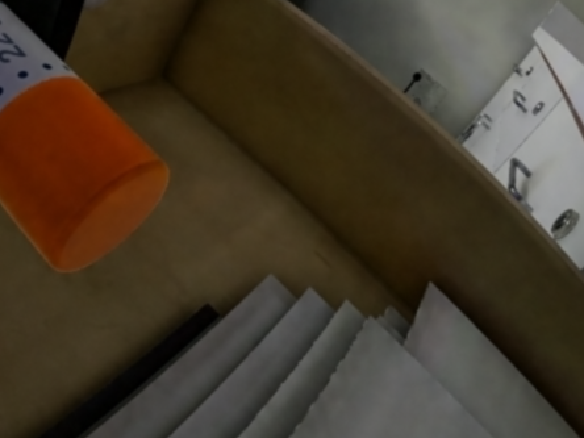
Which one is closer up, the surface at (434, 20) or the surface at (386, 425)?
A. the surface at (386, 425) B. the surface at (434, 20)
-> A. the surface at (386, 425)
how far is it the surface at (345, 136) to the surface at (386, 425)
A. 308 mm B. 142 mm
-> B. 142 mm
Not the pixel distance, the real one: how far is the surface at (313, 428) from the surface at (50, 80)?
A. 73 mm B. 127 mm C. 43 mm
-> B. 127 mm
what is distance of the surface at (313, 428) to the camera
A. 147 mm B. 81 mm
-> A. 147 mm
Do you think the surface at (119, 350) or the surface at (345, 136) is closer to the camera?
A. the surface at (345, 136) B. the surface at (119, 350)
-> B. the surface at (119, 350)
